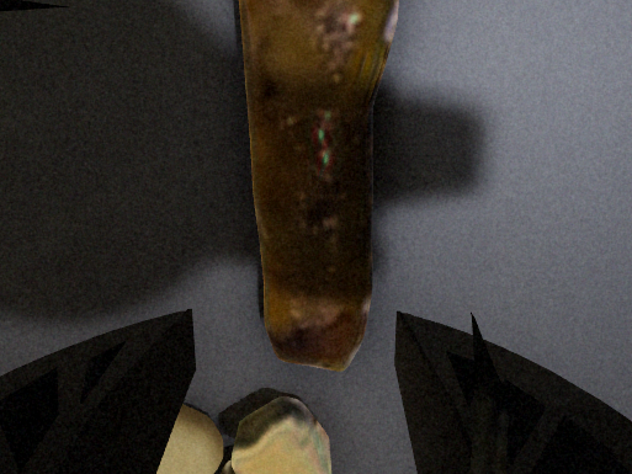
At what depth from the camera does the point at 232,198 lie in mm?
168

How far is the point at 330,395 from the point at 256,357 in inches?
0.77

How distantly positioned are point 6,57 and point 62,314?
57mm

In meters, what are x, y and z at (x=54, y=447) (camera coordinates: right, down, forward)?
(-0.028, 0.023, 0.090)

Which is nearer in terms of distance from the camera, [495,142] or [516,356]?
[516,356]

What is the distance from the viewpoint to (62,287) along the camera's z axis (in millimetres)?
177

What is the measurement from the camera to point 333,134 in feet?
0.487

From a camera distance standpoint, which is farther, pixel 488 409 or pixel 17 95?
pixel 17 95

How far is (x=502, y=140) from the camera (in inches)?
6.37

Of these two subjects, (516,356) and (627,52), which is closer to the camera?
(516,356)

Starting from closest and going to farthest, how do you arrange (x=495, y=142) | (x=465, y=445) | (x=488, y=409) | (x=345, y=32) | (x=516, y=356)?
(x=488, y=409) < (x=465, y=445) < (x=516, y=356) < (x=345, y=32) < (x=495, y=142)

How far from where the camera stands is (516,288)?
176 millimetres

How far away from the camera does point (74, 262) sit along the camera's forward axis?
17.5 centimetres

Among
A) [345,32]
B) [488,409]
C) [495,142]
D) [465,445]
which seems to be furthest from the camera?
[495,142]

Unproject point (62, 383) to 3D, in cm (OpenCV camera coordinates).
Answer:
(-3.2, 1.8, 10.4)

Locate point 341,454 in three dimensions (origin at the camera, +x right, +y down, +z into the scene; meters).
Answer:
(0.006, 0.052, 0.196)

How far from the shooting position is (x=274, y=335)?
17.2 cm

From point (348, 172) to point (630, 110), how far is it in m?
0.057

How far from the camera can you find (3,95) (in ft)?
0.521

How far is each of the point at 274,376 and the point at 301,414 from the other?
1.1 centimetres

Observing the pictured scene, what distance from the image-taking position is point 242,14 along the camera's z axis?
5.68 inches

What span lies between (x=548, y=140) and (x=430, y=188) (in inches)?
0.99

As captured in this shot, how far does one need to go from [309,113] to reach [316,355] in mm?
54
